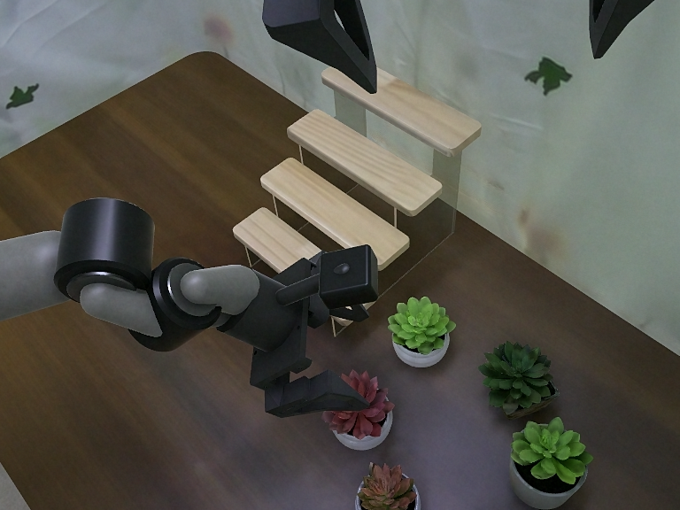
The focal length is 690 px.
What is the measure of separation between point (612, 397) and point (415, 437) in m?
0.213

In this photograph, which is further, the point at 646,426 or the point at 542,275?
the point at 542,275

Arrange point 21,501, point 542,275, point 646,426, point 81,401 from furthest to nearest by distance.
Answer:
1. point 21,501
2. point 542,275
3. point 81,401
4. point 646,426

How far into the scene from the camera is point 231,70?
1.132m

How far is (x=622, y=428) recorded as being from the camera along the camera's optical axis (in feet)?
2.303

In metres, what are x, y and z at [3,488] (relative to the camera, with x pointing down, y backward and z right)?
(0.502, -1.481, -0.723)

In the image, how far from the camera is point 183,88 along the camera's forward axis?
1.111 m

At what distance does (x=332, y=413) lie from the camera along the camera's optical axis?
0.688 m

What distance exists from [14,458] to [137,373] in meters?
0.150

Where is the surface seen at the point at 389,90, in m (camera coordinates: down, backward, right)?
(-0.184, -0.770, 0.055)

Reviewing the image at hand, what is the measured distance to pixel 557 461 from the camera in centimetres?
62.4

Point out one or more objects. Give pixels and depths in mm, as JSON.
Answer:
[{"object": "wooden tiered display shelf", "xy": [322, 205], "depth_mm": 788}, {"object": "dark green succulent", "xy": [524, 369], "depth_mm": 680}, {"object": "bright green succulent", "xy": [551, 462], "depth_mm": 617}, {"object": "light green succulent", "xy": [417, 345], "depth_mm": 715}]

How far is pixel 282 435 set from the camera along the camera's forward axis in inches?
28.43

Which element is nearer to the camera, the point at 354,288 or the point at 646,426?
the point at 354,288

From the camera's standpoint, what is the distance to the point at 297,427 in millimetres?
727

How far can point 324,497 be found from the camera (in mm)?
678

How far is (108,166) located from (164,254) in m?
0.205

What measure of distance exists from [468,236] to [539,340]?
0.551ft
